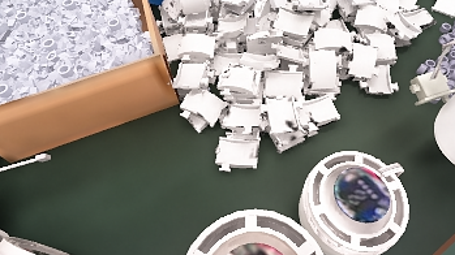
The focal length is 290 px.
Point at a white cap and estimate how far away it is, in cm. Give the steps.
Position in the image: (278, 87)
Opposite edges: (263, 81), (302, 81)
Size in the image = 302 - 263 = 39 px
Physical size: about 3.1 cm
Distance from the camera = focal length * physical size / size in the image = 290 * 3.1 / 39 = 23.1 cm
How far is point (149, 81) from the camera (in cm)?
21.1
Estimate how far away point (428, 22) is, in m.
0.280
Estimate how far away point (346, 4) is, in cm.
28.1
